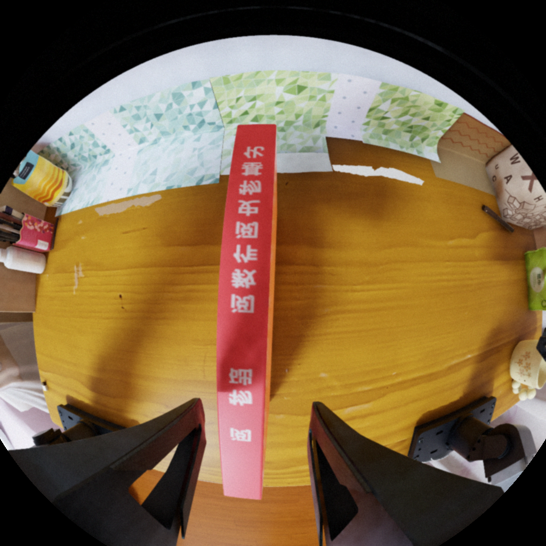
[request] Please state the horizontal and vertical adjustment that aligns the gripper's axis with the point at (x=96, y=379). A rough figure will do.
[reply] Aligning the claw with the point at (x=96, y=379) in the tool frame takes 28 centimetres to the left and 14 centimetres down.
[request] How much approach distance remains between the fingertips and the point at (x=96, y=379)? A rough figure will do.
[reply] 15 centimetres.
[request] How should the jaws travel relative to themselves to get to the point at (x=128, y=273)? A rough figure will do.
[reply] Estimate: 20 centimetres to the left, 3 centimetres up and 19 centimetres forward.
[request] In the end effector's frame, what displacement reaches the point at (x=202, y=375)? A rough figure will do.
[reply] Measured from the fingertips in the tool frame, the point at (x=202, y=375) lies 8 centimetres to the left, 9 centimetres down and 16 centimetres forward.
